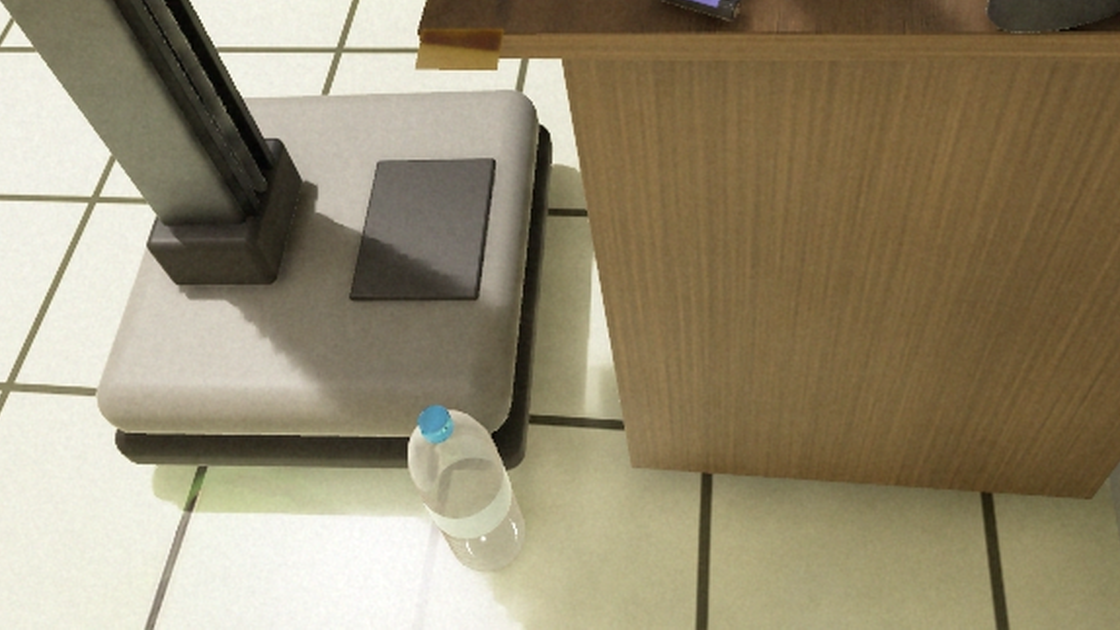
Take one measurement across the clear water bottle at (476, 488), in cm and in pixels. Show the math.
Physical span ≈ 8.6 cm
Endpoints: (429, 512), (507, 473)
Apparent span = √((507 - 429)² + (512 - 473)²) = 87 px
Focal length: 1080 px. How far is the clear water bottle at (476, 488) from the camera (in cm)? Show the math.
Depth = focal length · physical span / apparent span = 1080 · 8.6 / 87 = 106.8 cm
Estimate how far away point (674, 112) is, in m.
0.747
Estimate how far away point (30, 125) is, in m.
1.729
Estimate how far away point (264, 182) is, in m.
1.224
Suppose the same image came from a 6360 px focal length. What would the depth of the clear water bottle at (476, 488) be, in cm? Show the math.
Depth = focal length · physical span / apparent span = 6360 · 8.6 / 87 = 628.7 cm
